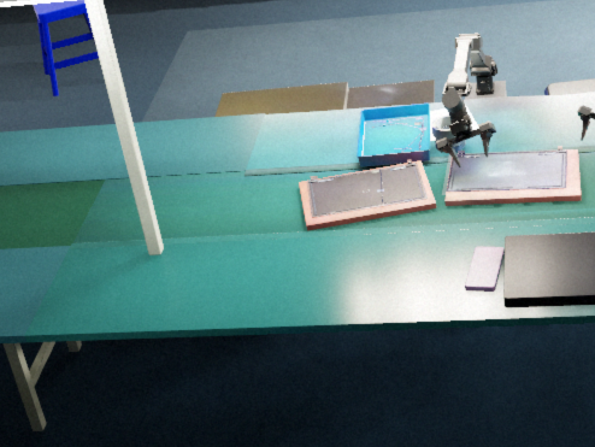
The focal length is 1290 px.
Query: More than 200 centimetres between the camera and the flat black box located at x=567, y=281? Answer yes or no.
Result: yes
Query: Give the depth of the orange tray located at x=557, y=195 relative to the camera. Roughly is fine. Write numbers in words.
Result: three hundred eighty-nine centimetres
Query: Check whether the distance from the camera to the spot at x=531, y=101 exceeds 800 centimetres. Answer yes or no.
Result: no
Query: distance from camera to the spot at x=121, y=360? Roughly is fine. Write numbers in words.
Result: four hundred seventy-nine centimetres
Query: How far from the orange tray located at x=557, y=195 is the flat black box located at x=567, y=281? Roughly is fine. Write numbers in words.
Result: forty-seven centimetres
